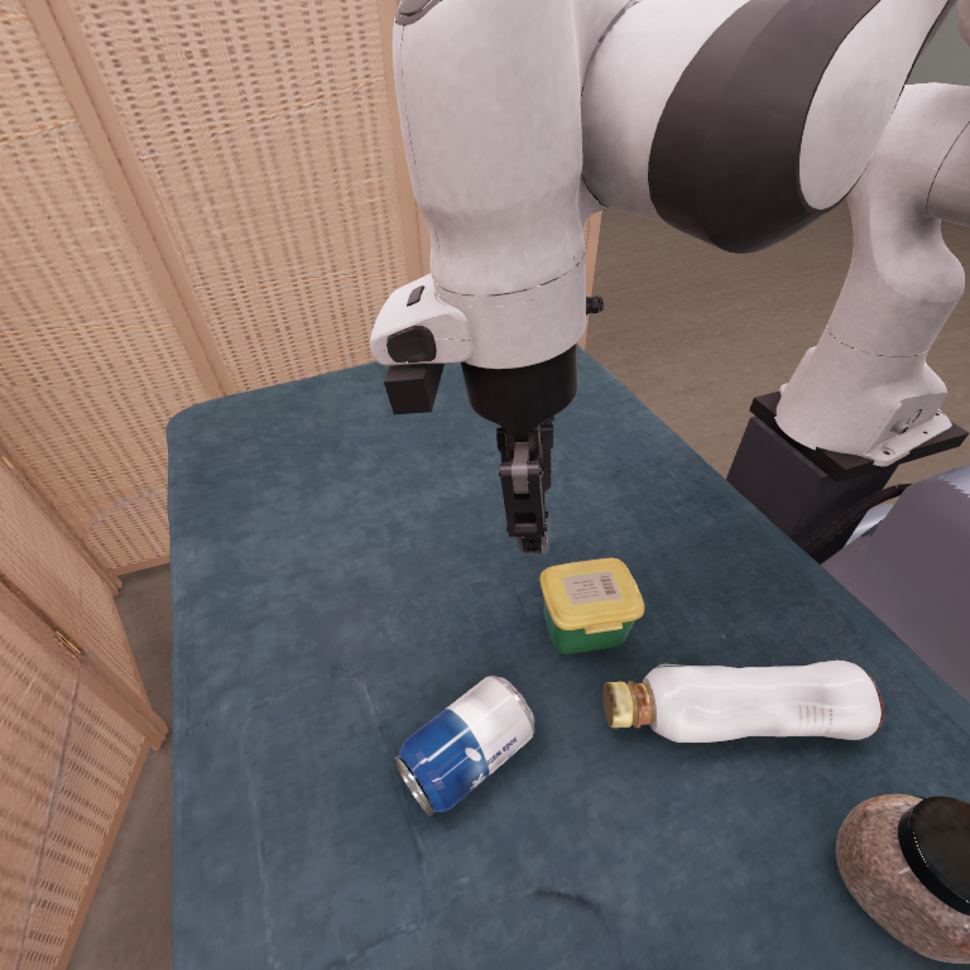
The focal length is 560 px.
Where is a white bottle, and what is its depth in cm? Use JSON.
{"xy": [714, 715], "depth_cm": 46.7}
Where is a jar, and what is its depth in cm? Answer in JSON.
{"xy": [877, 846], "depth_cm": 38.3}
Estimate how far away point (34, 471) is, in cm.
130.2
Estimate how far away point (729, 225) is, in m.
0.24
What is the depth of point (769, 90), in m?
0.21
